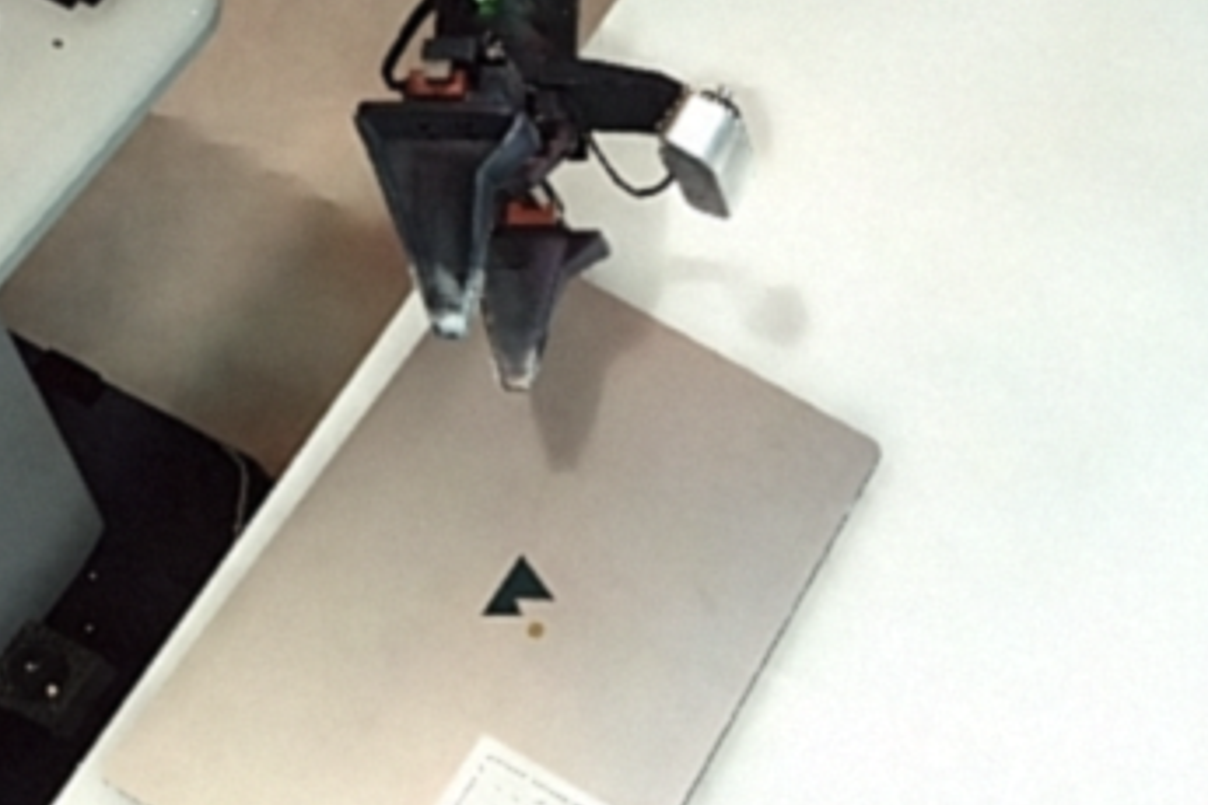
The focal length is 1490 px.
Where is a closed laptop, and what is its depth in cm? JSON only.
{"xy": [379, 670], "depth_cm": 67.2}
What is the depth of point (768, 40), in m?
0.86
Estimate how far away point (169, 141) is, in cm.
161.8
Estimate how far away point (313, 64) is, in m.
1.68
